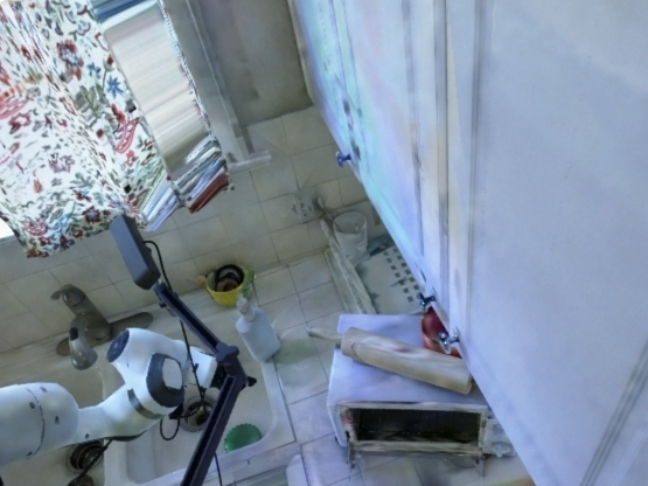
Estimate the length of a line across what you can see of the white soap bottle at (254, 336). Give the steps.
Real size ≈ 7.3 cm
Endpoints: (245, 342), (271, 327)
Size in the image = √((271 - 245)² + (342 - 327)²) = 30 px
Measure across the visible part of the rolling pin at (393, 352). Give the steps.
Real size ≈ 6.1 cm
Endpoints: (388, 370), (397, 340)
Size in the image = √((397 - 388)² + (370 - 340)²) = 31 px
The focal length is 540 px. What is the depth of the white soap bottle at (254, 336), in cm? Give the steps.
Distance = focal length × real size / size in the image = 540 × 7.3 / 30 = 131.4 cm
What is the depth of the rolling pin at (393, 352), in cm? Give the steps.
Distance = focal length × real size / size in the image = 540 × 6.1 / 31 = 106.3 cm
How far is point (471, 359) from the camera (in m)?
0.690
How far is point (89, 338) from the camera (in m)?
1.478
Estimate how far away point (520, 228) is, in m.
0.431
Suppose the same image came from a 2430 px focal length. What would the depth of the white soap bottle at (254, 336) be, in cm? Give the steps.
Distance = focal length × real size / size in the image = 2430 × 7.3 / 30 = 591.3 cm
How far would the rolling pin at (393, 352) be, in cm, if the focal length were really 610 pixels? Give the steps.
Distance = focal length × real size / size in the image = 610 × 6.1 / 31 = 120.0 cm
